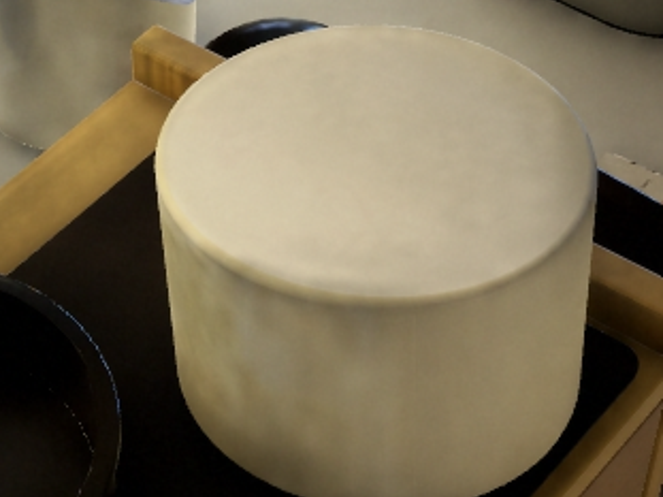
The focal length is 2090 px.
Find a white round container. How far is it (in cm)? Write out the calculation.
Location: (461, 199)
Edge pixels: (166, 268), (589, 268)
Apparent size = 589 - 166 = 423 px
True size ~ 6.1 cm
Distance = focal length * true size / apparent size = 2090 * 6.1 / 423 = 30.1 cm
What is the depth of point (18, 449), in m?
0.328
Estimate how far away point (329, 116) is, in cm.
31.1
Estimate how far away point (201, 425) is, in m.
0.325
